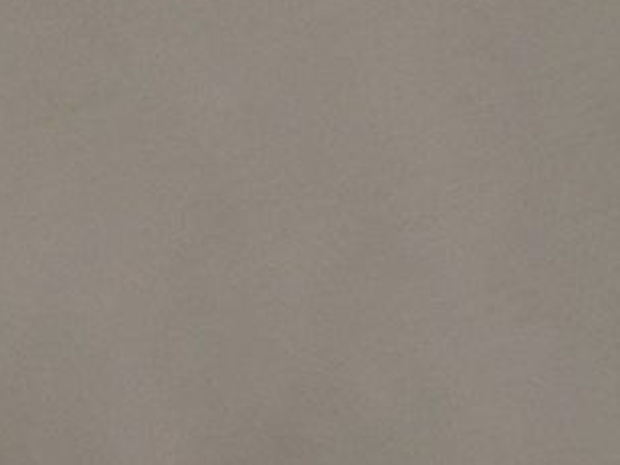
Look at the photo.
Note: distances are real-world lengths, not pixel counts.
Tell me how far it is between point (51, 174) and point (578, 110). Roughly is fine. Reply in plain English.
Straight-line distance, point (51, 174) to point (578, 110): 0.07 meters.
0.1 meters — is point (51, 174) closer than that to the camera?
nope
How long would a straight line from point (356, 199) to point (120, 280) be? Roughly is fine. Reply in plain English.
Point (120, 280) lies at a distance from point (356, 199) of about 0.03 meters.
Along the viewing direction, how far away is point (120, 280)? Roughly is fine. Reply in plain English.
From the look of it, point (120, 280) is 0.20 meters from the camera.
